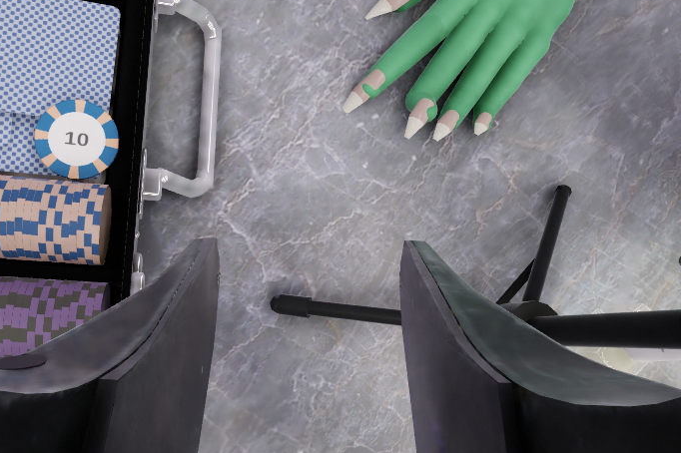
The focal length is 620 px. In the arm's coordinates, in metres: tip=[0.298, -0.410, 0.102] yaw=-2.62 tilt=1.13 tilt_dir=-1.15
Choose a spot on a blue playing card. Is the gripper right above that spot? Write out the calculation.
Blue playing card: pixel (50, 34)
Going straight down, the gripper lands at: (238, 290)
Error right in the image: about -0.098 m
Error up in the image: about 0.122 m
Image right, in the arm's axes = (cos(yaw), sin(yaw)) = (cos(-2.62), sin(-2.62)) = (-0.867, -0.498)
Image up, in the arm's axes = (-sin(yaw), cos(yaw)) = (0.498, -0.867)
Move = error right * image right + error up * image up = -0.098 * (-0.867, -0.498) + 0.122 * (0.498, -0.867) = (0.146, -0.057) m
Target = tip + move = (0.298, -0.410) + (0.146, -0.057) = (0.444, -0.467) m
Length of the move = sqrt(0.146^2 + (-0.057)^2) = 0.157 m
Lined up (within 0.02 m)? 0.157 >= 0.02, so no
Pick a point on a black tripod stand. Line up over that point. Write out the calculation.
Black tripod stand: pixel (599, 330)
Going straight down, the gripper lands at: (238, 290)
Error right in the image: about 0.124 m
Error up in the image: about -0.021 m
Image right, in the arm's axes = (cos(yaw), sin(yaw)) = (cos(-2.62), sin(-2.62)) = (-0.867, -0.498)
Image up, in the arm's axes = (-sin(yaw), cos(yaw)) = (0.498, -0.867)
Move = error right * image right + error up * image up = 0.124 * (-0.867, -0.498) + (-0.021) * (0.498, -0.867) = (-0.118, -0.044) m
Target = tip + move = (0.298, -0.410) + (-0.118, -0.044) = (0.180, -0.454) m
Length of the move = sqrt((-0.118)^2 + (-0.044)^2) = 0.126 m
Lined up to begin with (within 0.02 m)? 0.126 >= 0.02, so no
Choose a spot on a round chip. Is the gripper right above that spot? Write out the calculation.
Round chip: pixel (72, 151)
Going straight down, the gripper lands at: (238, 290)
Error right in the image: about -0.084 m
Error up in the image: about 0.063 m
Image right, in the arm's axes = (cos(yaw), sin(yaw)) = (cos(-2.62), sin(-2.62)) = (-0.867, -0.498)
Image up, in the arm's axes = (-sin(yaw), cos(yaw)) = (0.498, -0.867)
Move = error right * image right + error up * image up = -0.084 * (-0.867, -0.498) + 0.063 * (0.498, -0.867) = (0.104, -0.013) m
Target = tip + move = (0.298, -0.410) + (0.104, -0.013) = (0.402, -0.423) m
Length of the move = sqrt(0.104^2 + (-0.013)^2) = 0.105 m
Lined up (within 0.02 m)? 0.105 >= 0.02, so no
